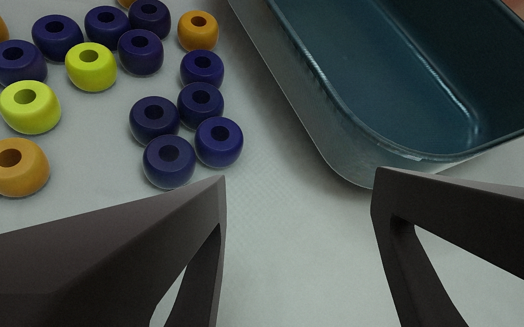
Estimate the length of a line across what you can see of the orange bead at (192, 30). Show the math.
Physical size ≈ 2.8 cm
Opposite edges: (177, 31), (219, 30)
Size in pixels = sqrt((219 - 177)^2 + (31 - 30)^2) = 42 px
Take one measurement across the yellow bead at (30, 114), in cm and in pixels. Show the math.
Physical size ≈ 3.0 cm
Opposite edges: (30, 80), (30, 134)
Size in pixels = 134 - 80 = 54 px
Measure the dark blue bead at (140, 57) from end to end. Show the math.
Physical size ≈ 3.0 cm
Opposite edges: (140, 29), (140, 75)
Size in pixels = 75 - 29 = 46 px
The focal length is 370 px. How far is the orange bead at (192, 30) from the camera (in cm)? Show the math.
Distance from the camera = focal length * physical size / size in pixels = 370 * 2.8 / 42 = 24.7 cm
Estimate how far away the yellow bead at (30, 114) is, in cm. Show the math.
Distance from the camera = focal length * physical size / size in pixels = 370 * 3.0 / 54 = 20.6 cm
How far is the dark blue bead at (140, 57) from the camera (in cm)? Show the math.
Distance from the camera = focal length * physical size / size in pixels = 370 * 3.0 / 46 = 24.1 cm
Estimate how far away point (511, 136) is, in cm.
18.2
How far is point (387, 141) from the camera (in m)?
0.166
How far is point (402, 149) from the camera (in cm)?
16.5
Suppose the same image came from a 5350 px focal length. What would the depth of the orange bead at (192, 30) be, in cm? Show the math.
Distance from the camera = focal length * physical size / size in pixels = 5350 * 2.8 / 42 = 356.7 cm
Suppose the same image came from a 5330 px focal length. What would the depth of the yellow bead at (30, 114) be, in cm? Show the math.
Distance from the camera = focal length * physical size / size in pixels = 5330 * 3.0 / 54 = 296.1 cm
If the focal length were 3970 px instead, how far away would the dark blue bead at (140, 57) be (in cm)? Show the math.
Distance from the camera = focal length * physical size / size in pixels = 3970 * 3.0 / 46 = 258.9 cm
